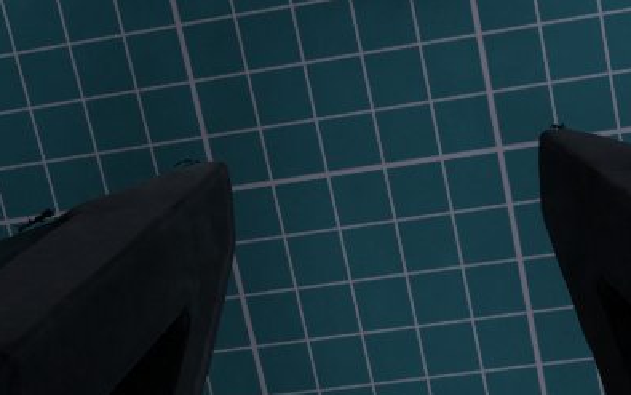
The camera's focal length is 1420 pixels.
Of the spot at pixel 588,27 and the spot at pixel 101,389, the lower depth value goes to the spot at pixel 101,389.
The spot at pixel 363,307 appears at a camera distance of 252 mm.
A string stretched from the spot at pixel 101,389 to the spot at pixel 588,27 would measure 134 mm.
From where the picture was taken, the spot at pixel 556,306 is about 245 mm away.
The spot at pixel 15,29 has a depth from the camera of 246 mm.
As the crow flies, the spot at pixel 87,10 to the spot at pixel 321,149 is 47 mm.
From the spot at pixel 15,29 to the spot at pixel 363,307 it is 78 mm.
